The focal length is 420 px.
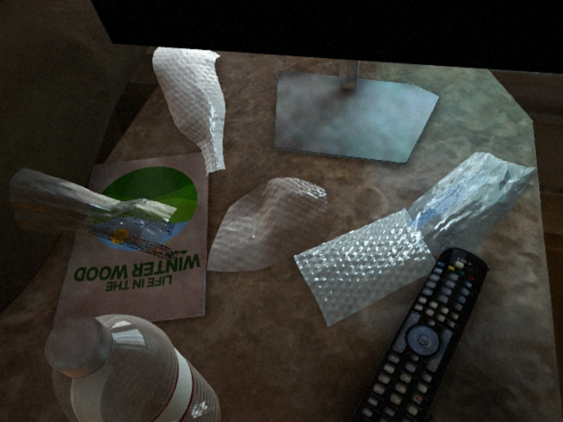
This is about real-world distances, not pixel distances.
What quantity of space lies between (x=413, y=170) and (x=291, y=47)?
0.670 ft

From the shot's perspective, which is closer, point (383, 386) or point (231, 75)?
point (383, 386)

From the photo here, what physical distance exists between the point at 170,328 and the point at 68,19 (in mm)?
425

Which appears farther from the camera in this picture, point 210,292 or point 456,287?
point 210,292

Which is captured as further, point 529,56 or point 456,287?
point 529,56

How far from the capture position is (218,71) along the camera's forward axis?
669 mm

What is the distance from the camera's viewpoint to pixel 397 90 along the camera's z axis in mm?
599

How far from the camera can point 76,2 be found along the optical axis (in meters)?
0.577

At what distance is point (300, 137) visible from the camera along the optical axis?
55.8 cm

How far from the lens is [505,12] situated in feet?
1.304

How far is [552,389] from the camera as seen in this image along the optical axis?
35.3cm

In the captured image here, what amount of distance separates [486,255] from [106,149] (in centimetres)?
73.1

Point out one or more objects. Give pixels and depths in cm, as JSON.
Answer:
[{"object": "clear wrapper", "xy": [57, 200], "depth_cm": 42.3}, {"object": "translucent bubble wrap", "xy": [196, 96], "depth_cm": 56.4}, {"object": "black remote control", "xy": [397, 380], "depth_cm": 34.8}, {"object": "clear plastic wrap", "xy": [395, 253], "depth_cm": 41.8}]

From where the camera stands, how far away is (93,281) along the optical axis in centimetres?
44.9

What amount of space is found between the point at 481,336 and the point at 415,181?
19.0 cm

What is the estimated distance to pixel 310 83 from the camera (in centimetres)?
62.7

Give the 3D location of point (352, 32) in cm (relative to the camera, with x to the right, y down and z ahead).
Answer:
(7.6, -19.1, 45.3)

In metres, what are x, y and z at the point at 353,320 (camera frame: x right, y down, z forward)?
(0.068, 0.105, 0.403)
